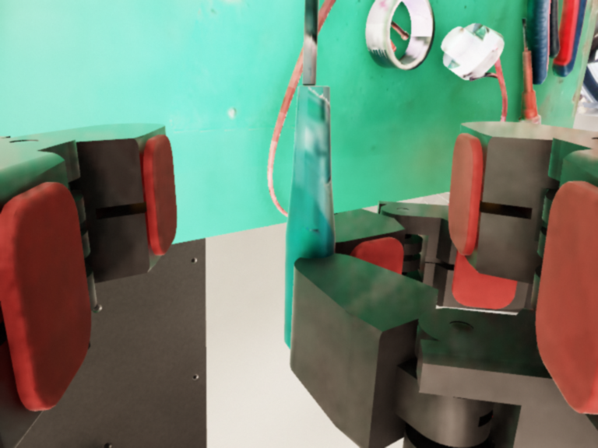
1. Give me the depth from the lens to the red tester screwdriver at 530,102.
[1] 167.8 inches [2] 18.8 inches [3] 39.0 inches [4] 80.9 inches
[2] 18.8 inches
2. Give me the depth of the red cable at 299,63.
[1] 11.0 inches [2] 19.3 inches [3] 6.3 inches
[1] 11.0 inches
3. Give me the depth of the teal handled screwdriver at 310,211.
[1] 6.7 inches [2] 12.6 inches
[1] 6.7 inches
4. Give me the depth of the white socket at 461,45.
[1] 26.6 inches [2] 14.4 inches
[2] 14.4 inches
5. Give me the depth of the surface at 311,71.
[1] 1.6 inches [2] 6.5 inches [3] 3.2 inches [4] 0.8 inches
[2] 6.5 inches
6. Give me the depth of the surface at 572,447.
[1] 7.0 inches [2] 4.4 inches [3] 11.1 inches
[2] 4.4 inches
